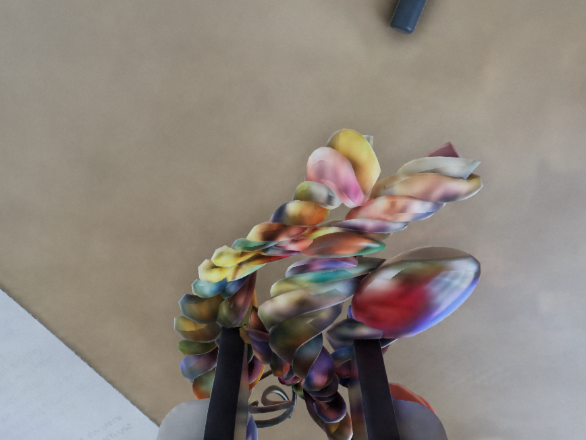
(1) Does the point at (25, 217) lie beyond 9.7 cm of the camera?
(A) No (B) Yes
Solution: (B) Yes
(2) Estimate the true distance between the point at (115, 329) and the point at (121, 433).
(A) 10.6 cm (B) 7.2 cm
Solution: (B) 7.2 cm
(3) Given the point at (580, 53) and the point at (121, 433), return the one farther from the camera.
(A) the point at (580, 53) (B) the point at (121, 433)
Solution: (B) the point at (121, 433)
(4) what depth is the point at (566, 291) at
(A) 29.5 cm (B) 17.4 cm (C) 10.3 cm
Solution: (B) 17.4 cm
